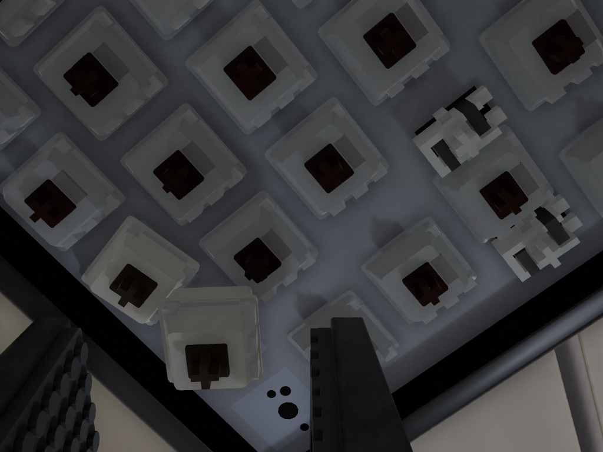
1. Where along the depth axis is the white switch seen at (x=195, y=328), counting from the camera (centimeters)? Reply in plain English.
The range from the camera to the white switch seen at (x=195, y=328) is 9.3 centimeters.
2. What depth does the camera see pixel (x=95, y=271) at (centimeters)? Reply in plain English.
The camera sees pixel (x=95, y=271) at a depth of 10.9 centimeters.
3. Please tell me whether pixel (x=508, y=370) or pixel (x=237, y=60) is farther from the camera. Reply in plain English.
Of pixel (x=508, y=370) and pixel (x=237, y=60), the one with the larger depth is pixel (x=508, y=370).
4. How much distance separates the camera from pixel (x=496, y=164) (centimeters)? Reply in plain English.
Looking through the camera, pixel (x=496, y=164) is about 10.1 centimeters away.
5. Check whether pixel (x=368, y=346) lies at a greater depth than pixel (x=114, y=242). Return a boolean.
False
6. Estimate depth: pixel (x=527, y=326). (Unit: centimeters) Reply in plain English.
From the viewpoint of this photo, pixel (x=527, y=326) is 11.2 centimeters away.
